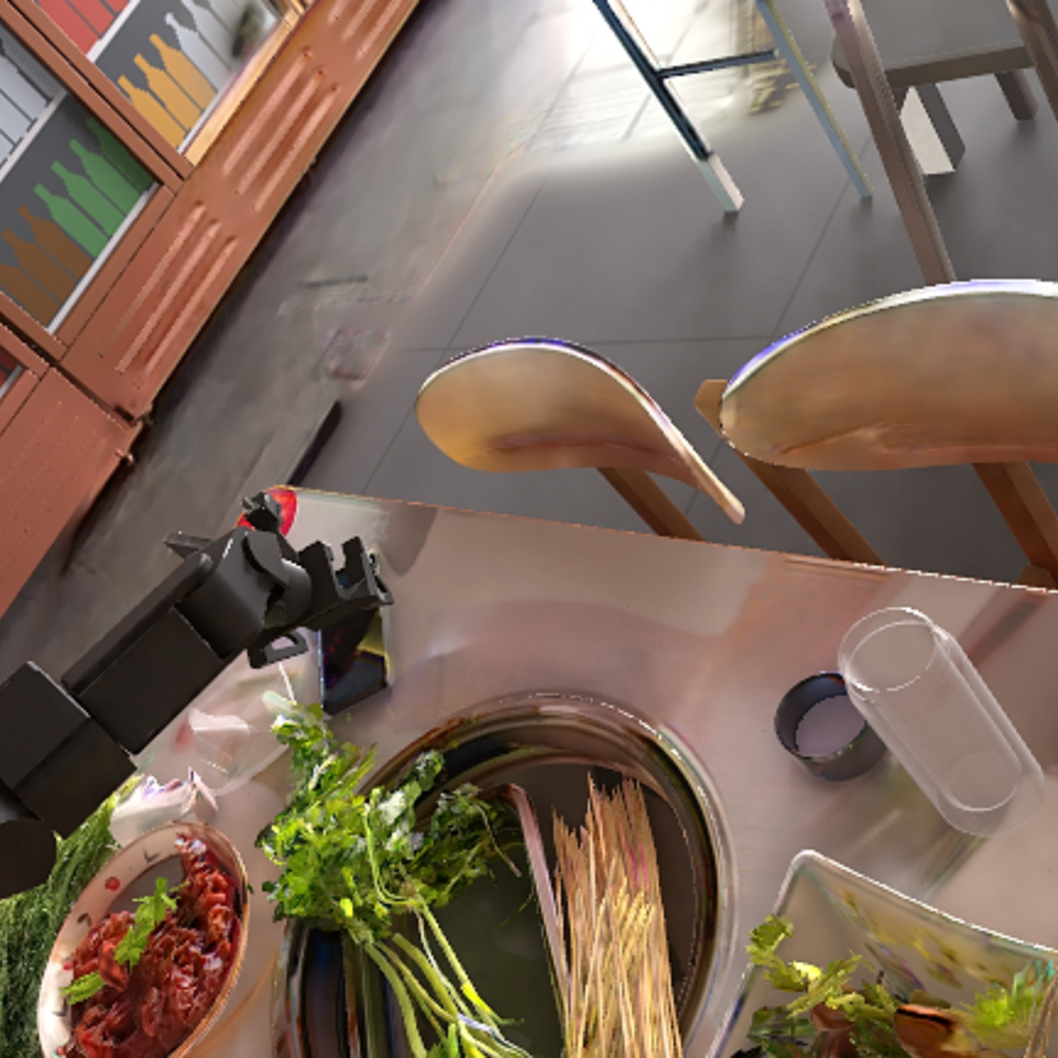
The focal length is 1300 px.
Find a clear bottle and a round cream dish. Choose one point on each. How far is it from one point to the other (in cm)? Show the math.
Clear bottle: pixel (934, 691), depth ≈ 67.9 cm
Round cream dish: pixel (52, 1046), depth ≈ 110.5 cm
Offset across the image ≈ 65.9 cm
Depth offset = 110.5 - 67.9 = 42.6 cm
Straight-line distance = √(offset across the image² + depth offset²) = √(65.9² + 42.6²) = 78.5 cm
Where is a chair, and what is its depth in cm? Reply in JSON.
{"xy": [917, 393], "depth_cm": 101.8}
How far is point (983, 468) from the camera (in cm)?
112.7
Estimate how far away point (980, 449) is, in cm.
104.3
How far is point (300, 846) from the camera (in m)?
1.075
